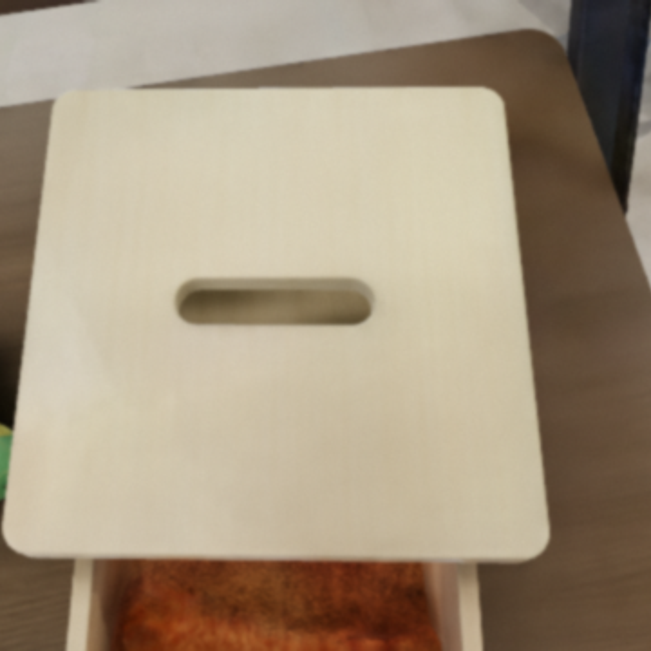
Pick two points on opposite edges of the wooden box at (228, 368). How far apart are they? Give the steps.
Actual size ≈ 14.7 cm
Endpoints: (22, 368), (531, 368)
Size in pixels = 531 - 22 = 509 px
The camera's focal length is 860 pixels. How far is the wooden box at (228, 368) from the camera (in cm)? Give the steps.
Distance = focal length * actual size / size in pixels = 860 * 14.7 / 509 = 24.8 cm
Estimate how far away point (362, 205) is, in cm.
26.6
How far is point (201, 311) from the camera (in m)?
0.363
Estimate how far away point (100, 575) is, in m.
0.250
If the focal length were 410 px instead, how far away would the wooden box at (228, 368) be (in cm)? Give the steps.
Distance = focal length * actual size / size in pixels = 410 * 14.7 / 509 = 11.8 cm
